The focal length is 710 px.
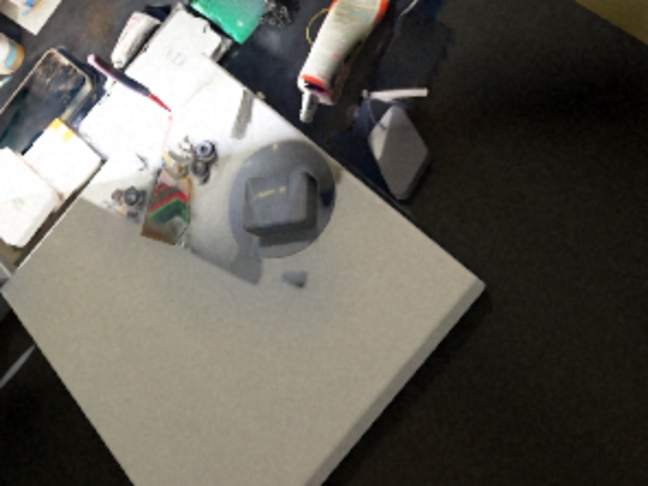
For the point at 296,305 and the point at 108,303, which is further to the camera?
the point at 108,303

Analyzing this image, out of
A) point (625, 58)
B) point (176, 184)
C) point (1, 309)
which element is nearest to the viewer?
point (625, 58)

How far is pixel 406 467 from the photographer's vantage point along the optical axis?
59.1 cm

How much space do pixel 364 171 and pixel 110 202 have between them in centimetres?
25.0

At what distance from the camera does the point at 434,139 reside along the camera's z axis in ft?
2.12

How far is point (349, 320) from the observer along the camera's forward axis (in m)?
0.60

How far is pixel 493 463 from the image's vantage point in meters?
0.56

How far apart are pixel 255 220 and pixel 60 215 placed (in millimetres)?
242

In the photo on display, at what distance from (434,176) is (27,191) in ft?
1.33

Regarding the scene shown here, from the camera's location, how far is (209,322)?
654 millimetres

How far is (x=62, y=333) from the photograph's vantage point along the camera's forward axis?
715 mm

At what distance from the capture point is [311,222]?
2.042 feet

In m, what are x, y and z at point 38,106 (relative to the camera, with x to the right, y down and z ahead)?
(-0.303, -0.152, 0.832)

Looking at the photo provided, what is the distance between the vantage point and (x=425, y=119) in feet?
2.15

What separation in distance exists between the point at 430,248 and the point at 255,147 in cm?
20.0

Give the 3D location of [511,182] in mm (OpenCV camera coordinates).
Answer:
(168, -53, 607)
